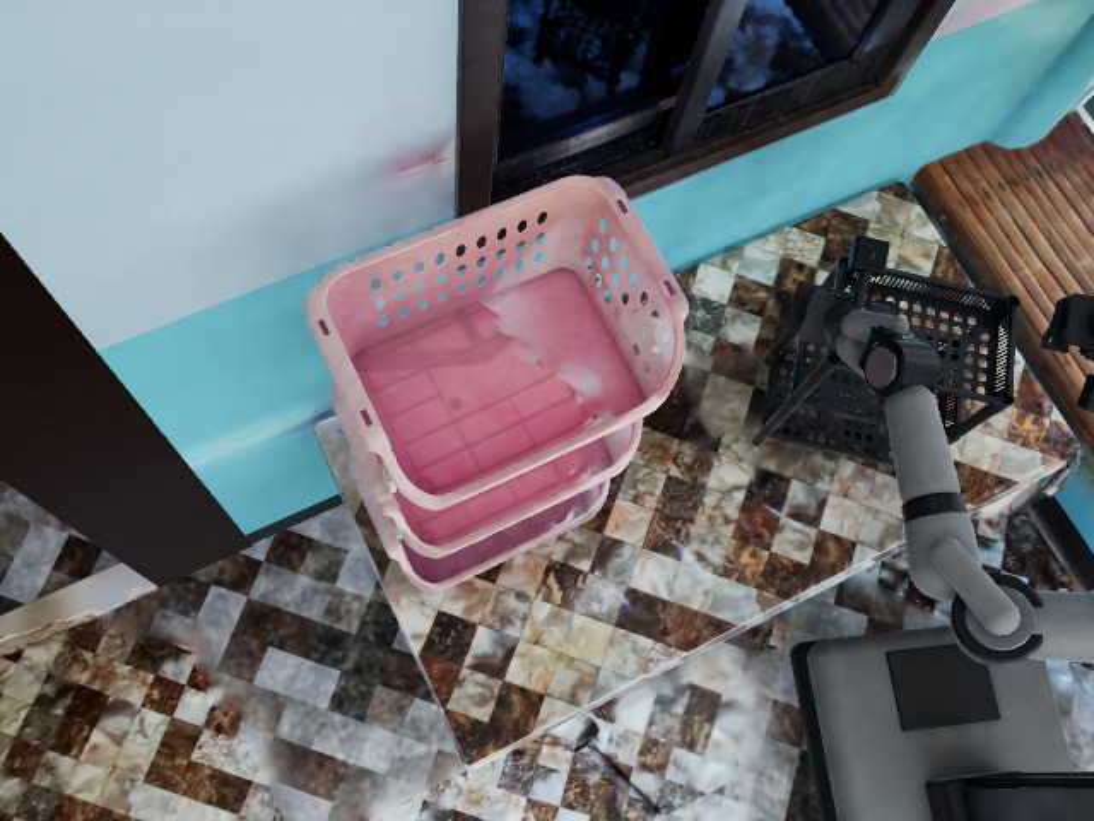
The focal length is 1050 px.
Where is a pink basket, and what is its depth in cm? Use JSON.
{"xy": [414, 397], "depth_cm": 118.5}
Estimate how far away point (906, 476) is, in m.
1.11
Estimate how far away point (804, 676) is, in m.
2.10
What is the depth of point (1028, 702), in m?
2.04
